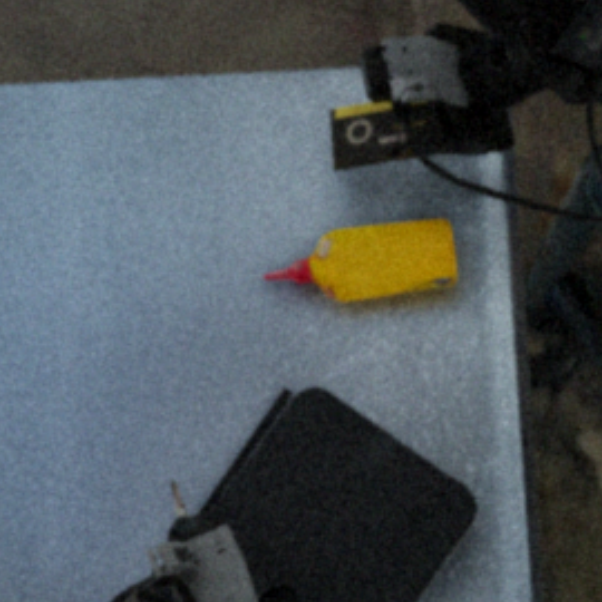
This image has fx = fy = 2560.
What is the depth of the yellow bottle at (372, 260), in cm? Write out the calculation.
True size ~ 12.1 cm
Endpoints: (309, 270), (454, 249)
Size in pixels = sqrt((454 - 309)**2 + (270 - 249)**2) = 147 px
Depth = focal length * true size / size in pixels = 2560 * 12.1 / 147 = 210.7 cm
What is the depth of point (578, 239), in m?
2.563
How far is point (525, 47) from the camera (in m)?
1.946
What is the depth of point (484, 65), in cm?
201.3
